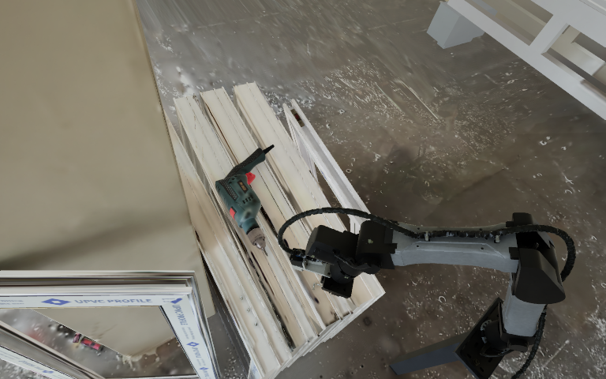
In this picture, how far from the camera is the spot at pixel <282, 212>?
(A) 36.1in
(B) 57.7in
Answer: A
From where this photo was taken, how far away is the green power drill @ <233, 185>?
(A) 6.7in
(B) 19.8in
(C) 34.1in
(D) 11.5in
Answer: C
Depth of the spot at pixel <259, 303> from the viewer?
(A) 30.6in
(B) 44.6in
(C) 20.9in
Answer: A
Work out how far the spot at pixel <529, 305> is from the camera's viewpoint.
(A) 11.7in
(B) 6.1in
(C) 22.3in
Answer: C
Guess how far the spot at pixel <71, 283> is from the lens.
(A) 18.8in
(B) 33.8in
Answer: A
Report the depth difference of the spot at pixel <199, 213> with respect to the spot at pixel <106, 283>.
(A) 9.7in
(B) 15.7in
(C) 25.6in
(D) 5.9in
Answer: B
What's the z-distance of the spot at pixel <327, 163> from the camera?
(A) 50.9in
(B) 20.5in
(C) 32.3in
(D) 13.0in
Answer: C
How far is the green power drill @ <233, 185> located from the spot at pixel <259, 303>?
(A) 20.7in
(B) 12.0in
Answer: B
